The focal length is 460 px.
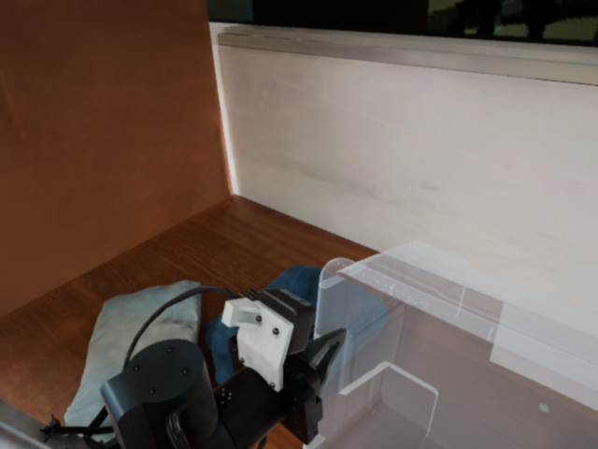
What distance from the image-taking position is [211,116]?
1012mm

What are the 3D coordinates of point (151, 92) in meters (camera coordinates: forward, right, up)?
(0.890, -0.285, 0.256)

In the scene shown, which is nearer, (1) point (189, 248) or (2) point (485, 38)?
(2) point (485, 38)

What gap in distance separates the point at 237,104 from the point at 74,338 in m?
0.56

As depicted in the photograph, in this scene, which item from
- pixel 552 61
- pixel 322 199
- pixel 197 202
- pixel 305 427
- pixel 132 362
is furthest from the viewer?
pixel 197 202

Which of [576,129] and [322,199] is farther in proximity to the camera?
[322,199]

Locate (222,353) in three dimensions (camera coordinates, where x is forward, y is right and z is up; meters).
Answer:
(0.659, -0.109, -0.184)

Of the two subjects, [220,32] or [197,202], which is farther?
[197,202]

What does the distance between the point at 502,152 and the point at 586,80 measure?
5.35 inches

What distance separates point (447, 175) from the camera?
2.372 feet

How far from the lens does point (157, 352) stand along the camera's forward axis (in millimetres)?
331

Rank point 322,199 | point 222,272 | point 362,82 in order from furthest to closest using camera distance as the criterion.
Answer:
point 322,199
point 222,272
point 362,82

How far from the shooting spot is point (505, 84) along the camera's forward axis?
1.984 ft

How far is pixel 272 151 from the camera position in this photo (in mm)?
983

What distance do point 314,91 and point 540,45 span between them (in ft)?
1.21

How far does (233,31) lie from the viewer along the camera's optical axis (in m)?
0.92

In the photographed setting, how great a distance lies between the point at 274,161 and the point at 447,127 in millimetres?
411

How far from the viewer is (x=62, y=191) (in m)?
0.82

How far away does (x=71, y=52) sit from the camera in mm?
758

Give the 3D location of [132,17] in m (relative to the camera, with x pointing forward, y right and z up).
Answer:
(0.812, -0.294, 0.365)

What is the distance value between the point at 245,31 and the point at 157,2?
167mm

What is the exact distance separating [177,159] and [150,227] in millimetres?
158

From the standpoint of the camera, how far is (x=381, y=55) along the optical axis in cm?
71.0
